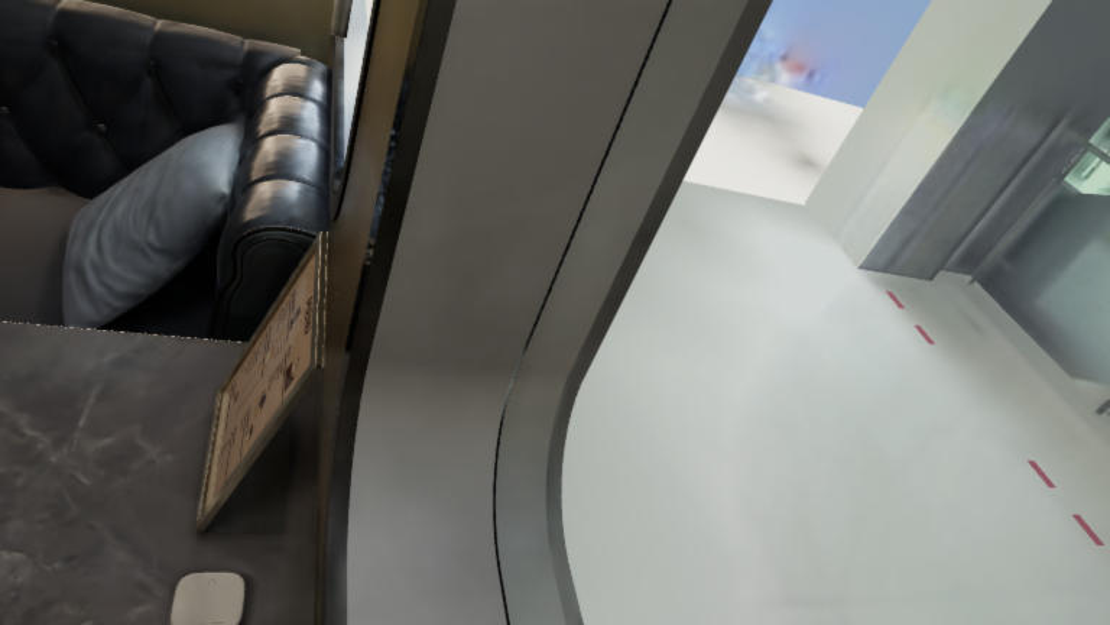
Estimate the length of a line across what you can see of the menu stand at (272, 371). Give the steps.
Physical size ~ 32.5 cm
Edge pixels: (232, 533), (300, 262)
Apparent size = sqrt((300 - 232)**2 + (533 - 262)**2) = 279 px
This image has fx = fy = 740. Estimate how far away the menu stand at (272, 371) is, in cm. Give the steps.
Distance = focal length * physical size / apparent size = 740 * 32.5 / 279 = 86.2 cm
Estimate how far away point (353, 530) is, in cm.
75.3
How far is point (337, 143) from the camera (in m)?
1.324
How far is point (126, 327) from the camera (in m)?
1.397
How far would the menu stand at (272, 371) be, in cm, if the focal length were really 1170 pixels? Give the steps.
Distance = focal length * physical size / apparent size = 1170 * 32.5 / 279 = 136.3 cm
